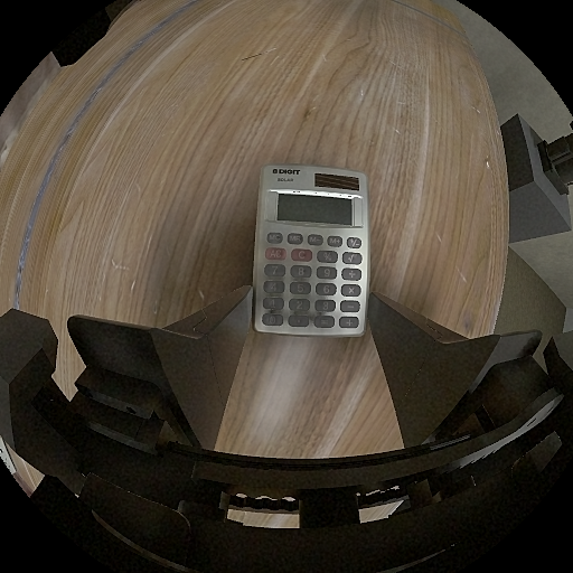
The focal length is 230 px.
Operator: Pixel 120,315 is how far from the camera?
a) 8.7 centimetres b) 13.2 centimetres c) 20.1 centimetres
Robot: b
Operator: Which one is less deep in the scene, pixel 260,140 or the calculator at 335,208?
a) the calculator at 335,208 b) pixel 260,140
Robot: a
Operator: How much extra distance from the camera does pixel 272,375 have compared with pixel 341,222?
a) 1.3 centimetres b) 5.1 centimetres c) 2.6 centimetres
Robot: c
